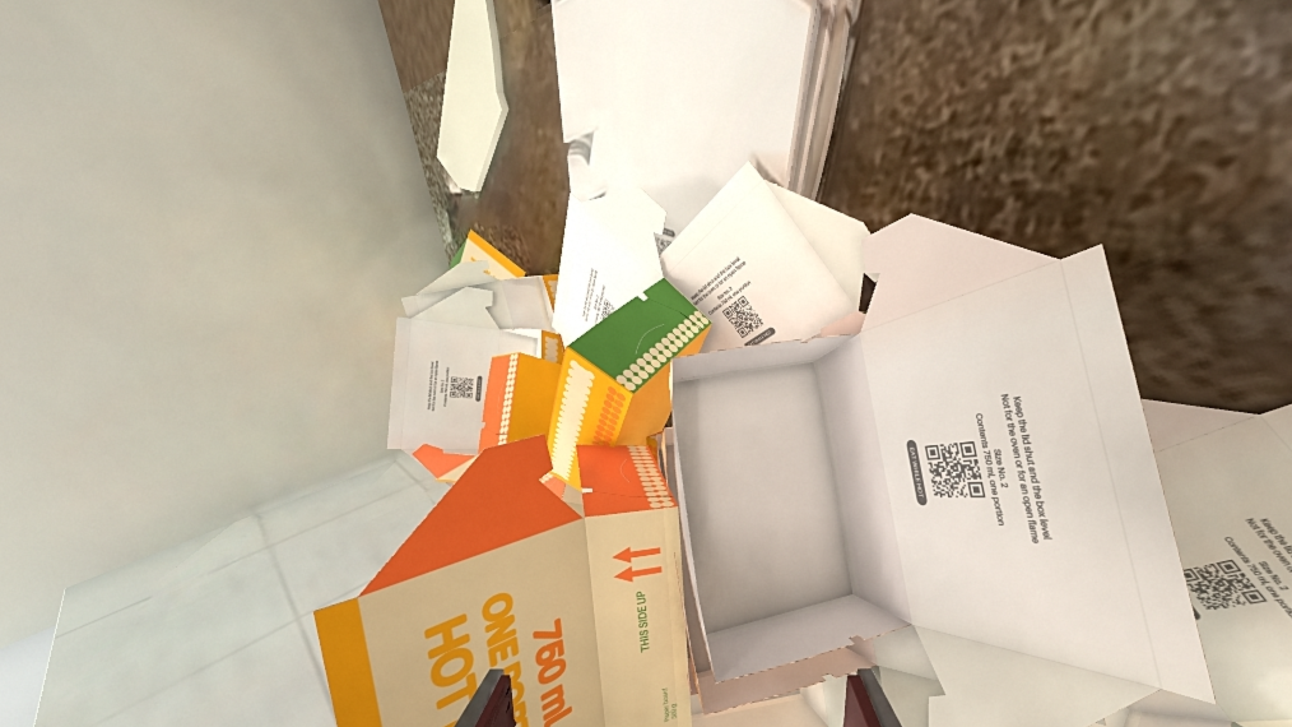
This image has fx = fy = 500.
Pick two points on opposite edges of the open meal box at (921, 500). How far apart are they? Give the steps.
True span ≈ 23.1 cm
Edges: (687, 559), (1151, 443)
Apparent span = √((1151 - 687)² + (559 - 443)²) = 478 px
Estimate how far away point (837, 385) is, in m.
0.323
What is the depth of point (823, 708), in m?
0.389
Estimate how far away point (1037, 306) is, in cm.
21.4
